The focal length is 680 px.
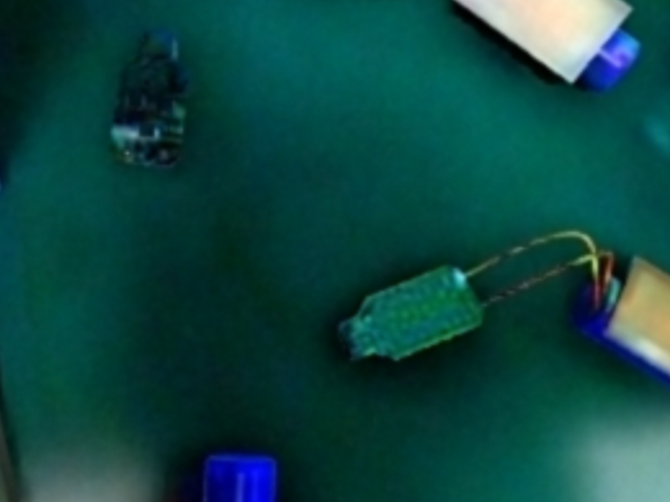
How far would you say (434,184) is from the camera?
0.22 metres

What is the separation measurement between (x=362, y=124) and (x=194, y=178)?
0.06m

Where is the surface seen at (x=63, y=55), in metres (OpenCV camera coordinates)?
(-0.083, -0.059, 0.198)

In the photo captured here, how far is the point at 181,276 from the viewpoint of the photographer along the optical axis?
19.5 cm

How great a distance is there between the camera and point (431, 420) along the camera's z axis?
0.21 m

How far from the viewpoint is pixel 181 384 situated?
19.0 centimetres

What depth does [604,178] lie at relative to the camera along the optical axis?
0.23 m

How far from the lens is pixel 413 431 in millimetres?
204

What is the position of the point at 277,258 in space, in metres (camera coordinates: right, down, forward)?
(-0.018, 0.002, 0.203)

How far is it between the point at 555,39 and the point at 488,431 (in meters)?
0.12

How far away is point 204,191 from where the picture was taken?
0.20 metres

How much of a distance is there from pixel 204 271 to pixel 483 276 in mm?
86

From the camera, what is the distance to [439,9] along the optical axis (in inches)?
9.09
